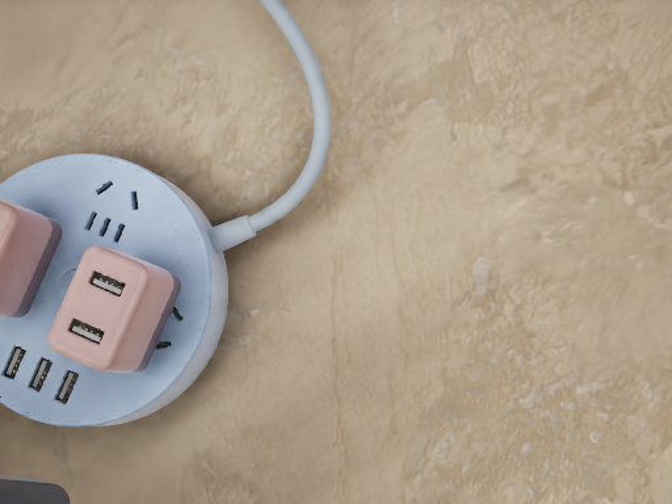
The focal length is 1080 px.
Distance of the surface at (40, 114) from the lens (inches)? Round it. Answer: 18
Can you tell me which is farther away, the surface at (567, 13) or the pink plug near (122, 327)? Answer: surface at (567, 13)
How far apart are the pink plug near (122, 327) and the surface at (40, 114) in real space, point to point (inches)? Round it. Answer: 5
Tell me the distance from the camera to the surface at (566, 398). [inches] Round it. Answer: 17
